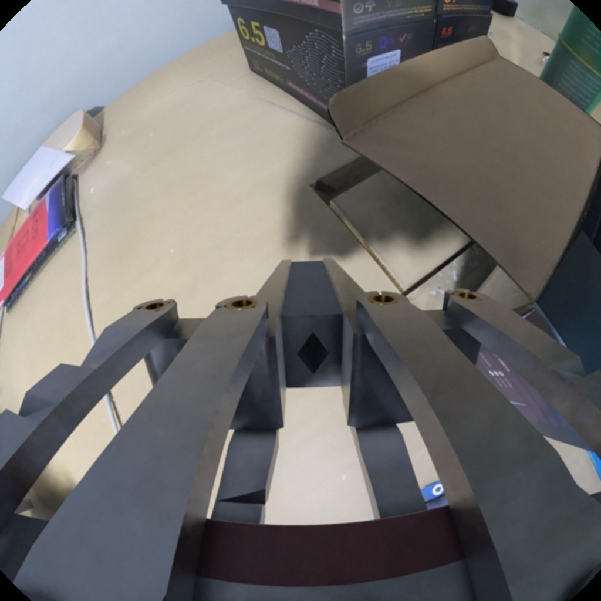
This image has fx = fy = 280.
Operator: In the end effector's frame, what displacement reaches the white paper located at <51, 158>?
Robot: Left: 31.0 cm, up: 12.9 cm and forward: 14.2 cm.
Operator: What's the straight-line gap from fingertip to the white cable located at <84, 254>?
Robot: 23.8 cm.
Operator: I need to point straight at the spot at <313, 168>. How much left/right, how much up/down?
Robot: Right: 0.6 cm and up: 6.4 cm.
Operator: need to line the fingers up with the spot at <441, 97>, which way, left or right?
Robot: Right.
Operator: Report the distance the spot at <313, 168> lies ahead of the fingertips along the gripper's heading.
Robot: 10.7 cm.
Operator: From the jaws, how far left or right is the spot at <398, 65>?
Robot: Right: 4.3 cm.
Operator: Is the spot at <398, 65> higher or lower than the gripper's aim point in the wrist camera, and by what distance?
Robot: Up: 10.7 cm.
